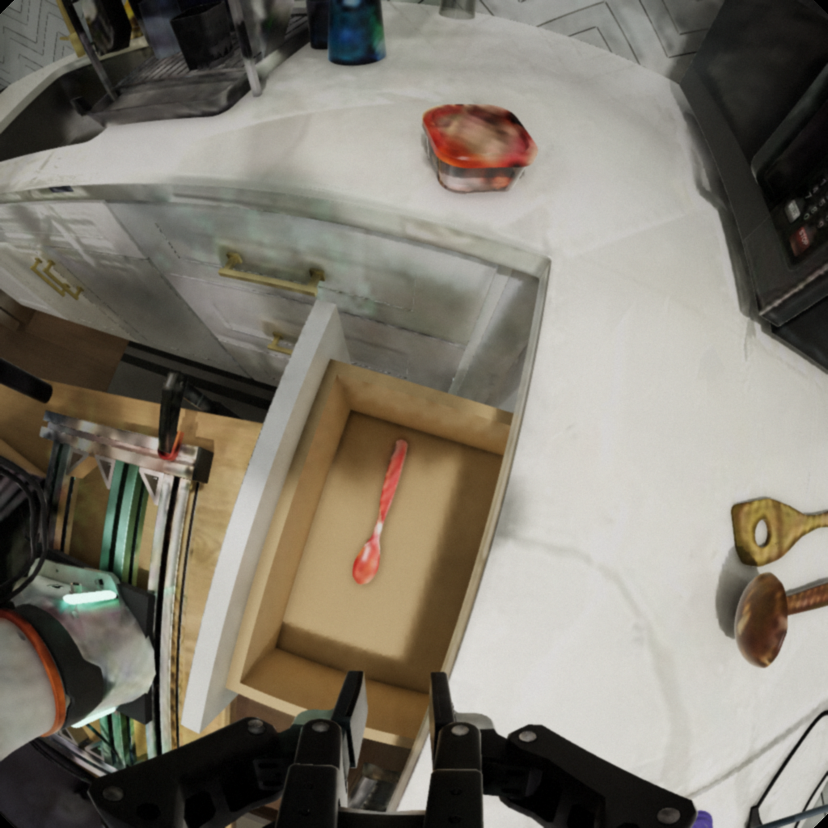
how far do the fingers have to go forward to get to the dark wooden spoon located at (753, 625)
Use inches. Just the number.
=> 1.8
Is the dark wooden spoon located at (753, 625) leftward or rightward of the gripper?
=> right
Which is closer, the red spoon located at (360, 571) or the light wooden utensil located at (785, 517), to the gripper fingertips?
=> red spoon
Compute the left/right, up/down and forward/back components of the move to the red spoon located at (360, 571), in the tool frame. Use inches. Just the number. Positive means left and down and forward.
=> [2.1, 1.0, 11.3]
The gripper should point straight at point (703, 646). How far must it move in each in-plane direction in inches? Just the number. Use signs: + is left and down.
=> [-9.2, 2.4]
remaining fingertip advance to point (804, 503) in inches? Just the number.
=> 4.6
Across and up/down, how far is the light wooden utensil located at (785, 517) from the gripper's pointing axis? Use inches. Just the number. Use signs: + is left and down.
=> [-13.4, -1.2]
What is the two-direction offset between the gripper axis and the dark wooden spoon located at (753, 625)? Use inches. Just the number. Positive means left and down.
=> [-9.3, 1.1]
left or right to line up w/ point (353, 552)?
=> left
